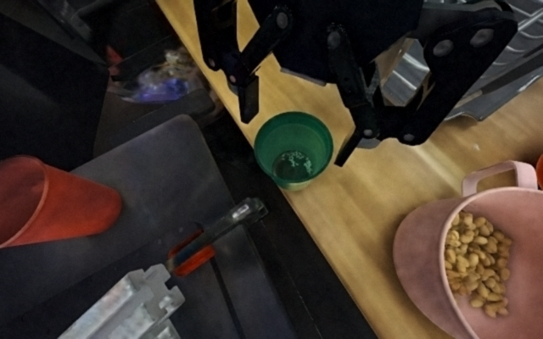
Which is farther out, the pink bowl at pixel [419, 250] or the dark green cup at pixel [284, 145]?
Answer: the dark green cup
From the camera's viewpoint, is the red cup at pixel [28, 219] closer in than pixel [374, 143]? Reply YES or NO.
Answer: NO
Work out how far pixel [490, 211] is from the dark green cup at pixel [284, 145]. Answer in inches. Roughly is fine.
Answer: 9 inches
Compute the norm of the vector from the pink bowl at pixel [419, 250] to the red cup at pixel [28, 219]. Answer in inches. Roughly is fine.
Answer: 15 inches
what is distance of pixel [8, 198] to the camera
Answer in inches. Roughly is fine.
Answer: 7 inches
Are the camera and pixel [425, 267] separated by more than 3 inches? Reply YES or NO.
Answer: YES
what depth is pixel [255, 106] at
Answer in inches. Roughly is fine.
Answer: 7 inches
What is the depth value of pixel [498, 310] in inches? Roughly is fine.
Answer: 7 inches
